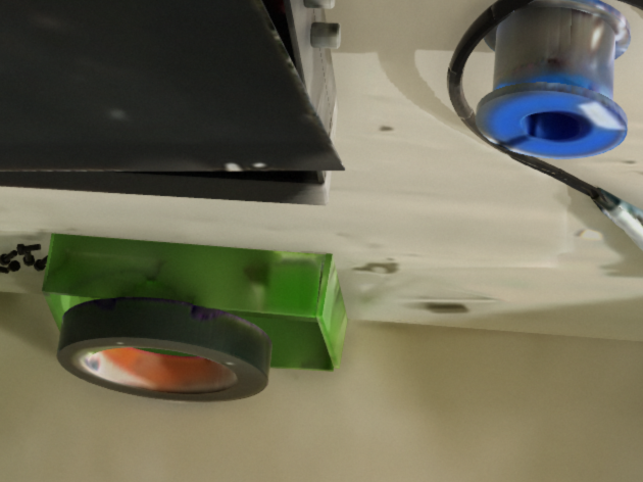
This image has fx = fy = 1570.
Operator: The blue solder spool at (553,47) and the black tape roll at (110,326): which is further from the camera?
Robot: The more distant is the black tape roll.
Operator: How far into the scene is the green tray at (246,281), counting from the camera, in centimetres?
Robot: Roughly 75.1 cm from the viewpoint.
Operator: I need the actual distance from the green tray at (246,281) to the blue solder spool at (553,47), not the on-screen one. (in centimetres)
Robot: Straight line: 28.0 cm.
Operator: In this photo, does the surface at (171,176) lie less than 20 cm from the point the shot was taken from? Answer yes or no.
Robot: no
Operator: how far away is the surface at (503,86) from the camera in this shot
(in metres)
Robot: Close to 0.513 m.
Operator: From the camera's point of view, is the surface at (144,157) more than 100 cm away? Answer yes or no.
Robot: no
